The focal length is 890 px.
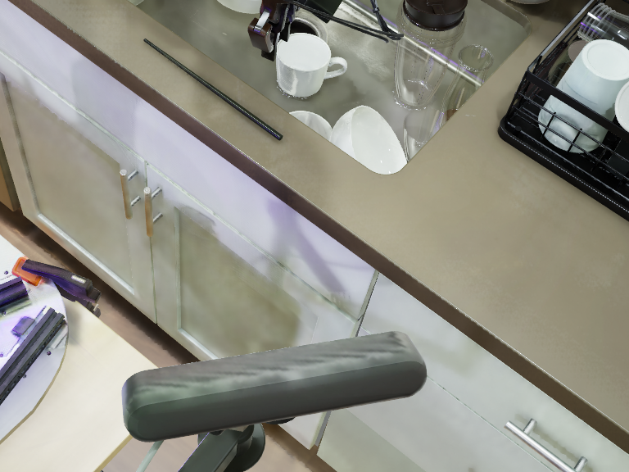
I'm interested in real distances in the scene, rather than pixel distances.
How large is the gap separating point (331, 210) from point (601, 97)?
364 millimetres

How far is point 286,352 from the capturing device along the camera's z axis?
0.519 metres

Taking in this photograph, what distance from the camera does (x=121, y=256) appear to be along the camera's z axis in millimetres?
1771

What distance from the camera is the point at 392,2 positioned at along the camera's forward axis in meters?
1.521

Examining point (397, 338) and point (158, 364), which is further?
point (158, 364)

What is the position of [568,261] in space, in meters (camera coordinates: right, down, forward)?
(0.321, 0.033, 1.127)

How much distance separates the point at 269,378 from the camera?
498mm

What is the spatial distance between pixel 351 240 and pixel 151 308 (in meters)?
0.824

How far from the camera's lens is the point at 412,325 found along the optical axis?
1179 mm

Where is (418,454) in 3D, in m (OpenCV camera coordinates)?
(0.169, 0.354, 1.446)

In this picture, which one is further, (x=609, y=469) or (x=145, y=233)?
(x=145, y=233)

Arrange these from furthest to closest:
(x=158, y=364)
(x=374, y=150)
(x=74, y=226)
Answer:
(x=158, y=364) → (x=74, y=226) → (x=374, y=150)

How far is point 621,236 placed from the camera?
115.6cm

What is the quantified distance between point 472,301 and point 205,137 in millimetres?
413

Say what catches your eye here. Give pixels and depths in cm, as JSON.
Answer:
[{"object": "cabinet door", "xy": [84, 208], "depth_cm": 172.4}, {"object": "clear blender cup", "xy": [436, 51], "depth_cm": 134.5}, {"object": "white mug", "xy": [309, 50], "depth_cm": 143.5}]

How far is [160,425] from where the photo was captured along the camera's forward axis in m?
0.487

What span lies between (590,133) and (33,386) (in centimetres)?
76.8

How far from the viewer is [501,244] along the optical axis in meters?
1.129
